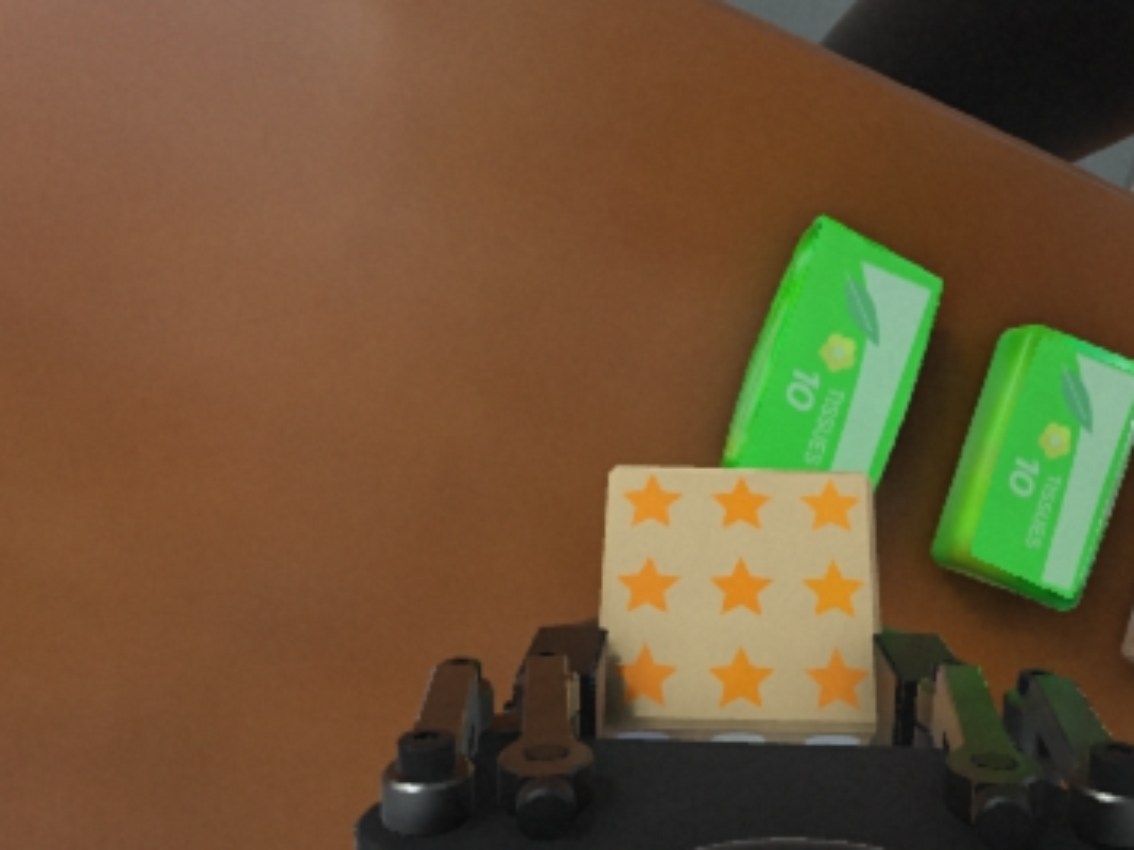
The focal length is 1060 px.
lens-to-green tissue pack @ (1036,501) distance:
33.2 cm
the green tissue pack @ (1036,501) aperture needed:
5.1 cm
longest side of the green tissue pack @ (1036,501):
8.2 cm
